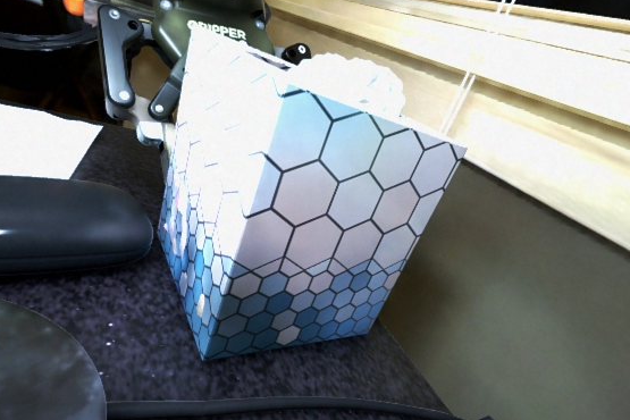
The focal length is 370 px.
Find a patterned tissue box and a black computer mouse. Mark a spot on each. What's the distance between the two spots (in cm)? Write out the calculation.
Patterned tissue box: pixel (257, 189), depth ≈ 13.4 cm
Black computer mouse: pixel (111, 217), depth ≈ 18.8 cm
Offset in the image plane ≈ 8.7 cm
Depth offset = 18.8 - 13.4 = 5.4 cm
Distance = √(offset in the image plane² + depth offset²) = √(8.7² + 5.4²) = 10.2 cm
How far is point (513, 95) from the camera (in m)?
0.294
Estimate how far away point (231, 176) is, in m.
0.149
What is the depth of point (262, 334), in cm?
18.1
